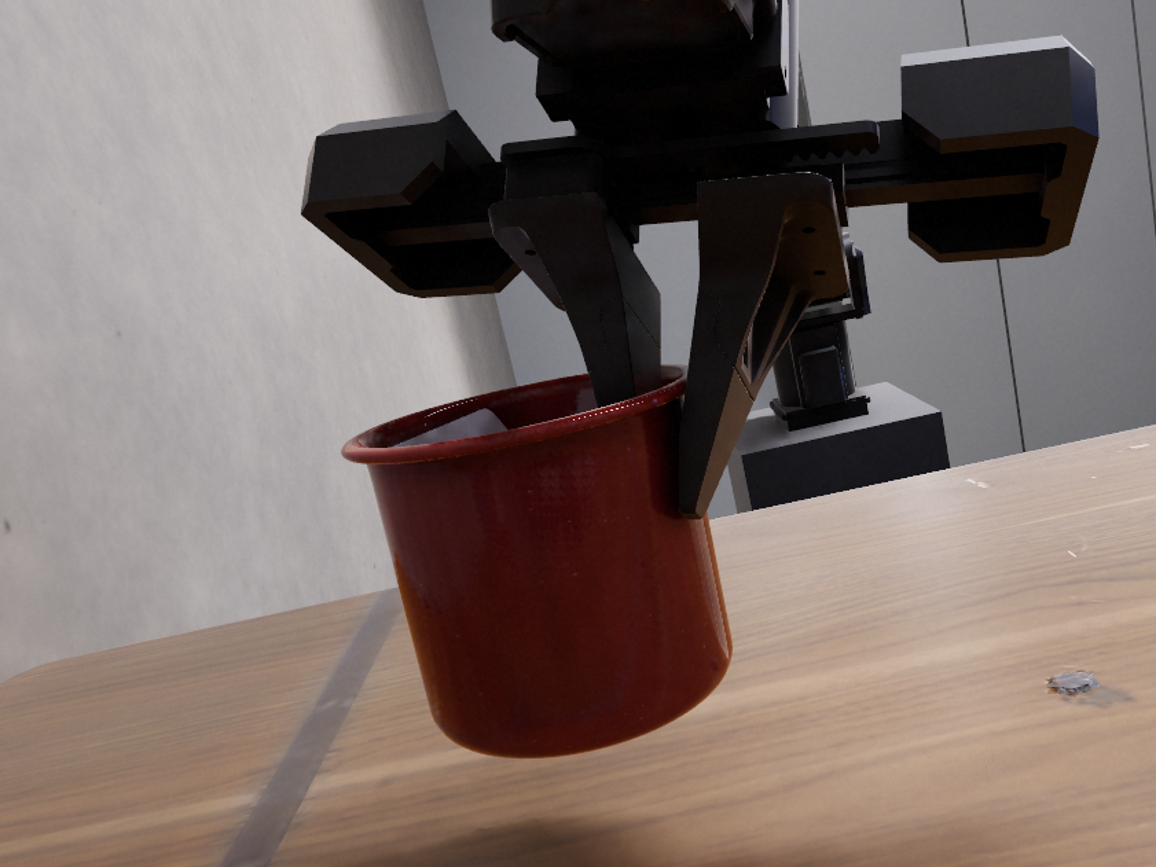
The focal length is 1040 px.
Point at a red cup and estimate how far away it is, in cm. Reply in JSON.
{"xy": [575, 643], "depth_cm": 23.5}
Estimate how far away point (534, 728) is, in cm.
24.0
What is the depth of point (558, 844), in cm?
30.3
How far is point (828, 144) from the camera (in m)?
0.242
